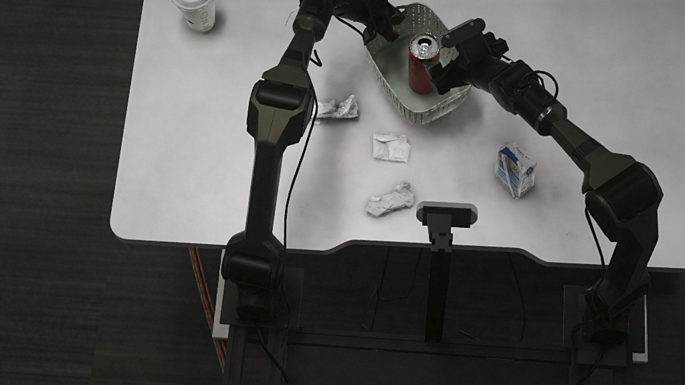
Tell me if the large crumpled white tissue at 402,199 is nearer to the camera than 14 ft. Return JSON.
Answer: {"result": true}
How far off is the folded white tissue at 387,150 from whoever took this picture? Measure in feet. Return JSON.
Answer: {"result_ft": 7.5}
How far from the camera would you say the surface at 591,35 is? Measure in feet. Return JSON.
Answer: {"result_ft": 7.8}
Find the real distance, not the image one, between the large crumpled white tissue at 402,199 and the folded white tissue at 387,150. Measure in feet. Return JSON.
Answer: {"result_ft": 0.4}
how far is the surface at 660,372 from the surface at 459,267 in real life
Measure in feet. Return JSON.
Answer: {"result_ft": 1.8}
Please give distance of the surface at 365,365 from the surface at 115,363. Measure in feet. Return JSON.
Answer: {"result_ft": 3.2}
